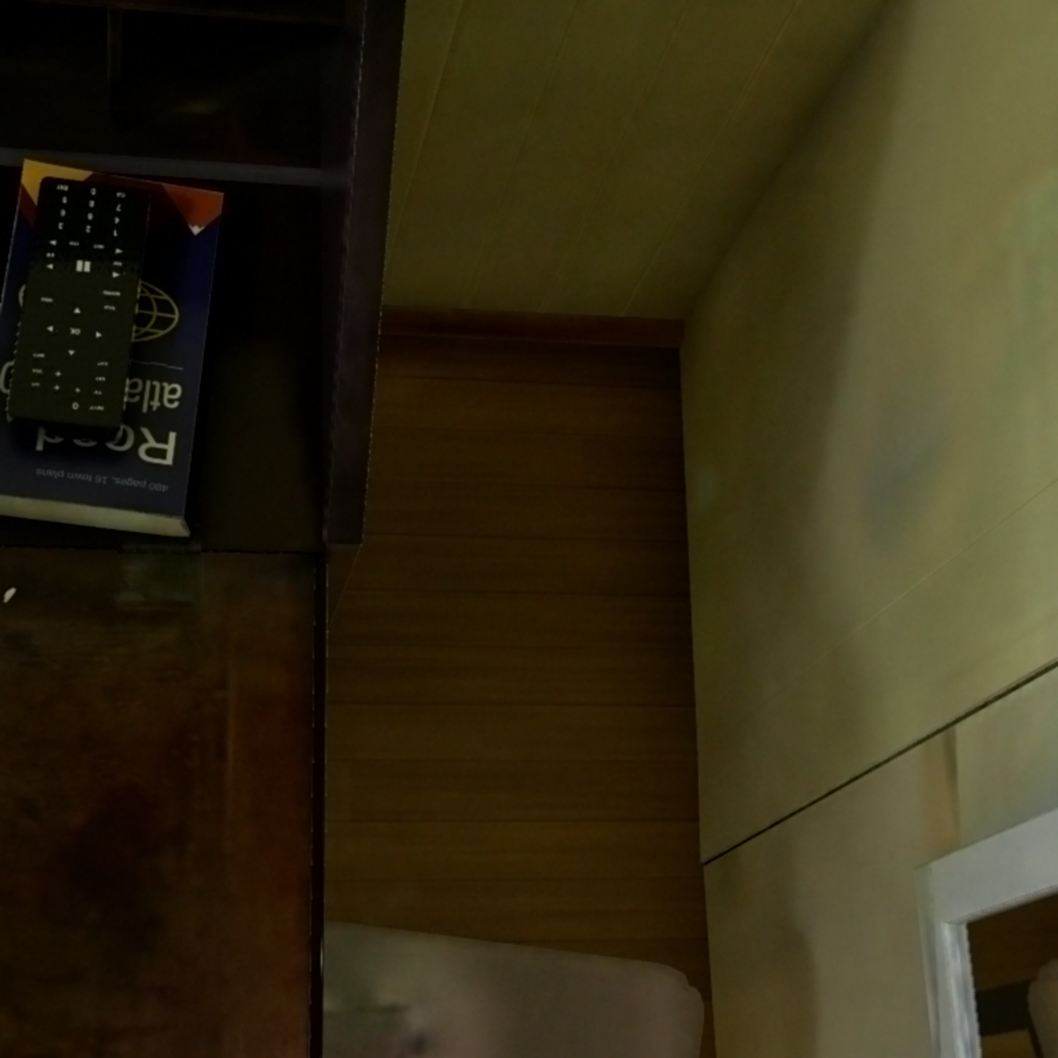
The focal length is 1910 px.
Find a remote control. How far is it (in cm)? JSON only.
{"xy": [72, 237], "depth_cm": 99.0}
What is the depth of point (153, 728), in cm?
98.7
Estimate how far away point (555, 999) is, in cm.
131.1
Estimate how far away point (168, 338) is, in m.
1.011
